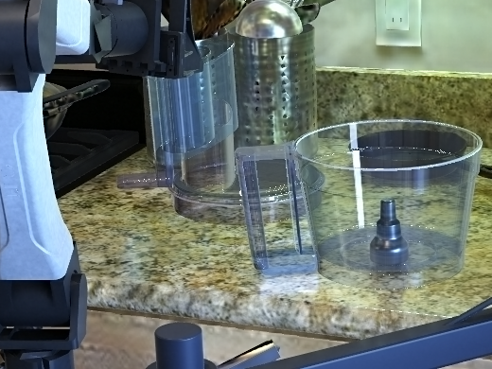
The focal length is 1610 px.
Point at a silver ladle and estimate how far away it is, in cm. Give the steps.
Pixel: (255, 25)
Edge pixels: (237, 17), (298, 17)
Size in the image = 298 - 237 = 61 px
True size: about 7.9 cm
Depth = focal length * true size / size in the image = 1610 * 7.9 / 61 = 208.5 cm
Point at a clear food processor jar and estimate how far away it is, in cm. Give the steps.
Pixel: (395, 183)
Edge pixels: (243, 204), (472, 204)
Size in the image = 472 - 243 = 229 px
True size: about 24.7 cm
Depth = focal length * true size / size in the image = 1610 * 24.7 / 229 = 173.7 cm
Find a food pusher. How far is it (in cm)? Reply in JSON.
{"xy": [180, 131], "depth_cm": 179.1}
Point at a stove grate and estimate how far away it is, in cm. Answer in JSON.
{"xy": [84, 163], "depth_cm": 219.9}
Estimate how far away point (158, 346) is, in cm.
93.5
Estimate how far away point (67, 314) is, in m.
1.438
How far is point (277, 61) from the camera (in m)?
2.171
